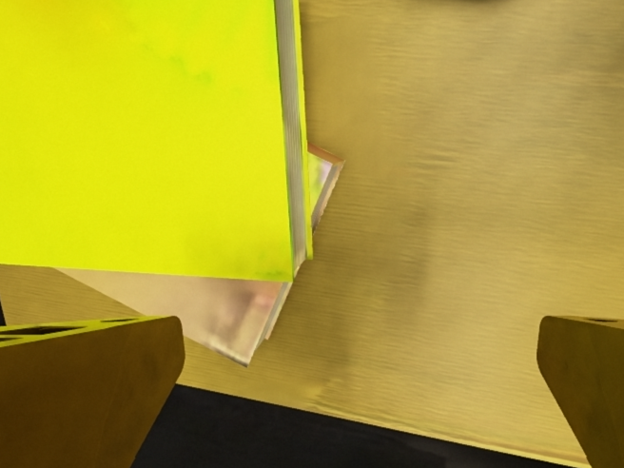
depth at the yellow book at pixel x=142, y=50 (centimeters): 17.9
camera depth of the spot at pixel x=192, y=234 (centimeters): 20.1
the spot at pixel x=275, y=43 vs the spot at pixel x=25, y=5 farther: spot at pixel x=25, y=5
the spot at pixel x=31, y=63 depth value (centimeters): 20.2
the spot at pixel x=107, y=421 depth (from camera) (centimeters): 6.9
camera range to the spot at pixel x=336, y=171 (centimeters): 23.9
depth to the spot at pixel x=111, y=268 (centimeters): 22.8
